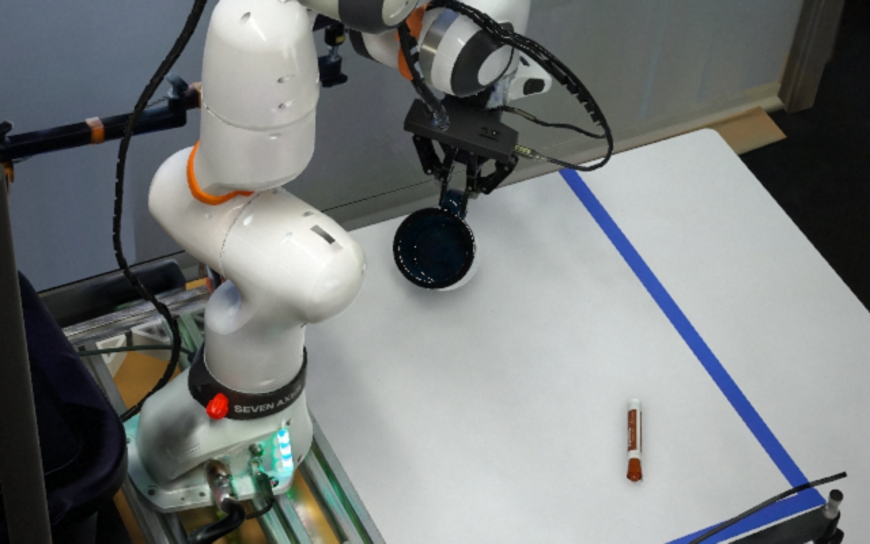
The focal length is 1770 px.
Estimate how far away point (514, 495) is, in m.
2.108
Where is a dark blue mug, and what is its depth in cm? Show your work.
Location: (435, 260)
Edges: (424, 208), (447, 289)
Span in the image = sqrt((447 - 424)^2 + (289 - 208)^2) = 84 px
Physical span ≈ 10.7 cm
Distance from the camera = focal length * physical span / span in the image = 1770 * 10.7 / 84 = 225.5 cm
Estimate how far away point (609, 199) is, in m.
2.472
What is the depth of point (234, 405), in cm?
194.0
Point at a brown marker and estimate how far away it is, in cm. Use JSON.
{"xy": [631, 442], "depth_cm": 215.5}
